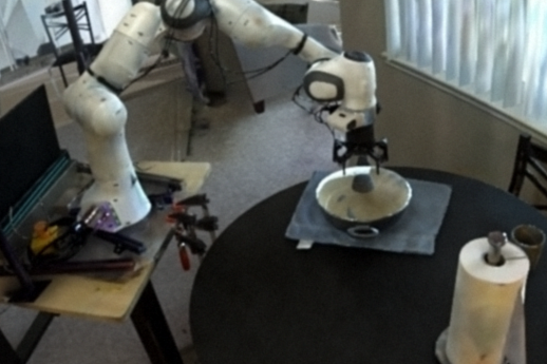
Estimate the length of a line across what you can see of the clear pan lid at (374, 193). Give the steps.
True size ≈ 26.7 cm
Edge pixels: (315, 193), (410, 193)
Size in the image = 410 − 315 = 95 px
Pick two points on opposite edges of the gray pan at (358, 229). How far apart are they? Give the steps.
True size ≈ 19.6 cm
Edge pixels: (328, 223), (399, 220)
Size in the image = √((399 − 328)² + (223 − 220)²) = 71 px
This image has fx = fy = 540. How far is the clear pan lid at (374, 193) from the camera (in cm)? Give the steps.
Depth = focal length × true size ÷ size in the image = 540 × 26.7 ÷ 95 = 151.8 cm
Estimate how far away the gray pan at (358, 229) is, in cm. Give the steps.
Depth = focal length × true size ÷ size in the image = 540 × 19.6 ÷ 71 = 149.1 cm
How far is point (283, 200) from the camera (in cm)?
163.8
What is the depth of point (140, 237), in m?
1.457
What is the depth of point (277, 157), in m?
3.276
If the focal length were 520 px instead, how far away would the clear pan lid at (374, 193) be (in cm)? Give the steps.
Depth = focal length × true size ÷ size in the image = 520 × 26.7 ÷ 95 = 146.1 cm
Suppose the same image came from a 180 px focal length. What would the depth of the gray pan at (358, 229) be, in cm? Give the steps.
Depth = focal length × true size ÷ size in the image = 180 × 19.6 ÷ 71 = 49.7 cm
